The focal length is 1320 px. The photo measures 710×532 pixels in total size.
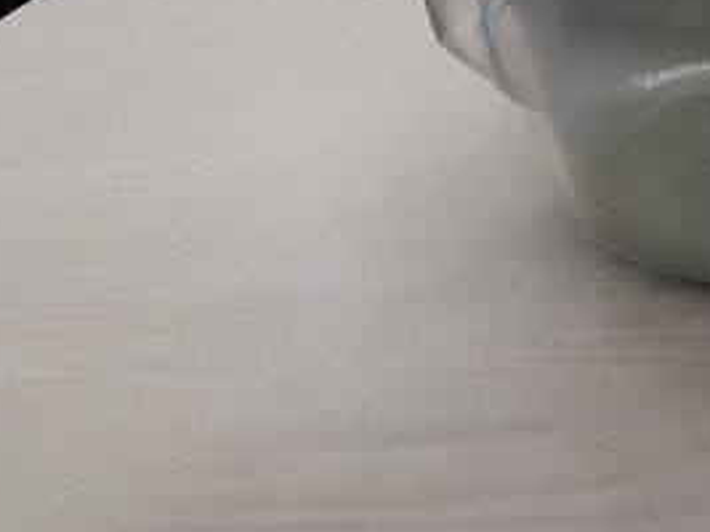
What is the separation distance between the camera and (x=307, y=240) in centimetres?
32.1

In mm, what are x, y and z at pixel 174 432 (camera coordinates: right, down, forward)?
(-35, 32, 264)

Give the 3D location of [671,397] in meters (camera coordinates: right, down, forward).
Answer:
(0.054, 0.022, 0.225)

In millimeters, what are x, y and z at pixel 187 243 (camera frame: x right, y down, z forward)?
(-43, -6, 340)

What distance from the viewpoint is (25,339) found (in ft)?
1.048

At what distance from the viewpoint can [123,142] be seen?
0.422 m

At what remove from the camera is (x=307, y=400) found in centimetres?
25.9

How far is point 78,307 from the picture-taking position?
1.070 feet

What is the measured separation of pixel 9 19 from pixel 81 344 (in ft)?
1.154

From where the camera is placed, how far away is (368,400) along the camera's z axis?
9.95 inches

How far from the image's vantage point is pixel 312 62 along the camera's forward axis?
0.437 metres

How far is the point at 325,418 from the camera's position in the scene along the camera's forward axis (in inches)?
9.91

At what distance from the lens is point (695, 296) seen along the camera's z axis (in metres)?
0.250
